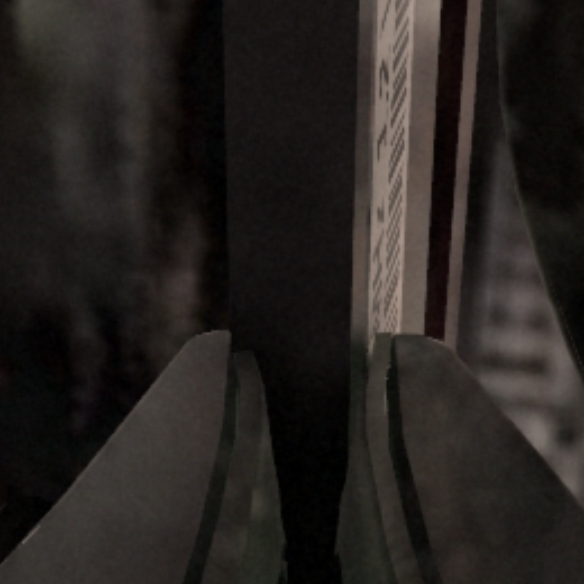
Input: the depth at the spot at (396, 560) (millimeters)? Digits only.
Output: 62
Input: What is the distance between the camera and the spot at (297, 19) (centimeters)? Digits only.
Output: 7.7
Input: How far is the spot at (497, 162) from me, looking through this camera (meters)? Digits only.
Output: 0.126
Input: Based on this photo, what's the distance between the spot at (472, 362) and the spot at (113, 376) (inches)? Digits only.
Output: 1.3
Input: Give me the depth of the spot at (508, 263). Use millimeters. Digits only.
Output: 130
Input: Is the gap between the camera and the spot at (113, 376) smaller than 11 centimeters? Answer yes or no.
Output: No
